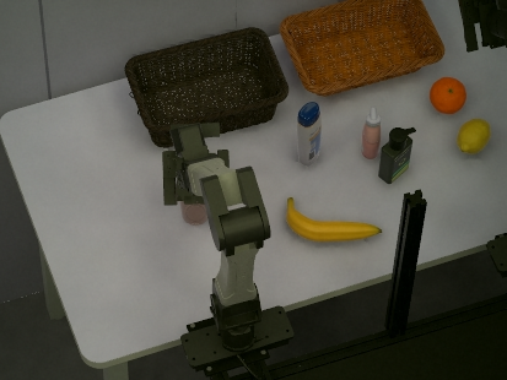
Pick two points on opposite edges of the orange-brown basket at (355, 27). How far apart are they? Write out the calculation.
Real size ≈ 29.8 cm
Edges: (292, 60), (433, 22)
Size in pixels = √((433 - 292)² + (60 - 22)²) = 146 px
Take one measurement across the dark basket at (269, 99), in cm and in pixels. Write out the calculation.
Real size ≈ 29.2 cm
Edges: (137, 105), (280, 68)
Size in pixels = √((280 - 137)² + (105 - 68)²) = 148 px
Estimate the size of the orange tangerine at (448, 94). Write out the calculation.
Real size ≈ 7.2 cm
Edges: (448, 77), (448, 114)
Size in pixels = 114 - 77 = 37 px
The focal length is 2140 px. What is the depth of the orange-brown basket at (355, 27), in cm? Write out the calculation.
Distance from the camera = focal length · real size / size in pixels = 2140 · 29.8 / 146 = 436.8 cm
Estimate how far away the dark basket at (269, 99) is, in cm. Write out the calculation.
Distance from the camera = focal length · real size / size in pixels = 2140 · 29.2 / 148 = 422.2 cm
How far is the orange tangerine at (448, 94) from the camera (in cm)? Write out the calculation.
Distance from the camera = focal length · real size / size in pixels = 2140 · 7.2 / 37 = 416.4 cm
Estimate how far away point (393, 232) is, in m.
4.089
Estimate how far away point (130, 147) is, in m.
4.196
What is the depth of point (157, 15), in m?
4.162
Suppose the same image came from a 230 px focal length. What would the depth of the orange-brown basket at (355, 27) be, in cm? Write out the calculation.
Distance from the camera = focal length · real size / size in pixels = 230 · 29.8 / 146 = 46.9 cm
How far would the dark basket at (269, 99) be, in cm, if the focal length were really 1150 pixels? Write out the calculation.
Distance from the camera = focal length · real size / size in pixels = 1150 · 29.2 / 148 = 226.9 cm
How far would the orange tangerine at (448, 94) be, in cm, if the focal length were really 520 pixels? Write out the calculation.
Distance from the camera = focal length · real size / size in pixels = 520 · 7.2 / 37 = 101.2 cm
